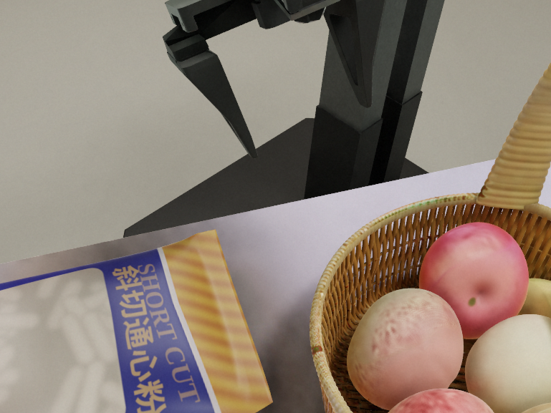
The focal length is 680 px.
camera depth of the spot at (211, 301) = 0.5 meters
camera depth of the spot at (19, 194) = 1.6 meters
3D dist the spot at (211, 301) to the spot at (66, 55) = 1.7 meters
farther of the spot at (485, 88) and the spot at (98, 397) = the spot at (485, 88)
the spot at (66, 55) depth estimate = 2.0 meters
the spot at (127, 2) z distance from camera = 2.2 meters
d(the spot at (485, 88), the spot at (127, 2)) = 1.2 meters
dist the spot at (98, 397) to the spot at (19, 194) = 1.3 meters
